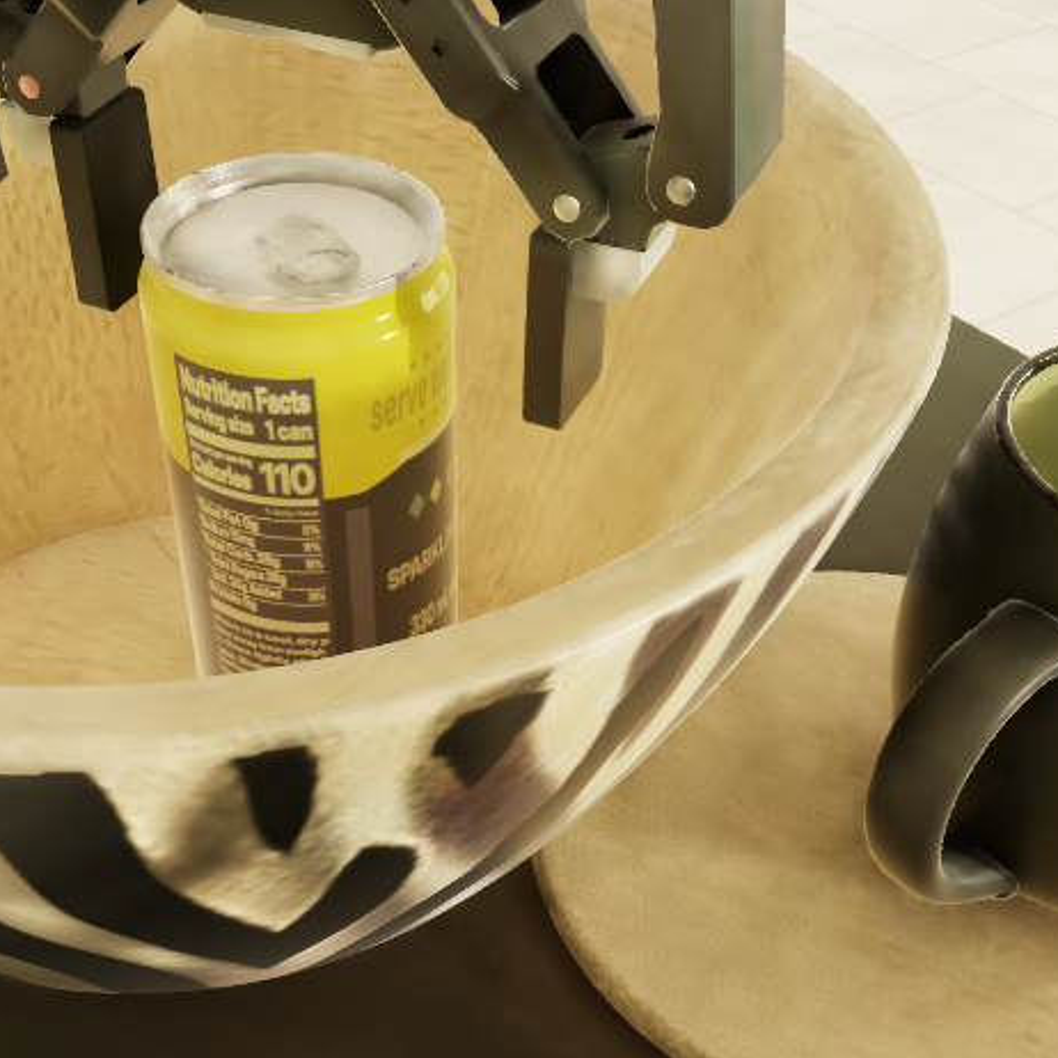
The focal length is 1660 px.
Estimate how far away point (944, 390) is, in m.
0.560
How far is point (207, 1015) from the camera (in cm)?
35.9
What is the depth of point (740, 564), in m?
0.238
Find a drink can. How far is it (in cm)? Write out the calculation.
Pixel: (246, 356)
Opposite edges: (160, 427), (455, 381)
Span in the image = √((455 − 160)² + (427 − 381)²) = 299 px
Real span ≈ 5.5 cm
Distance from the camera = focal length × real span / span in the image = 1660 × 5.5 / 299 = 30.5 cm
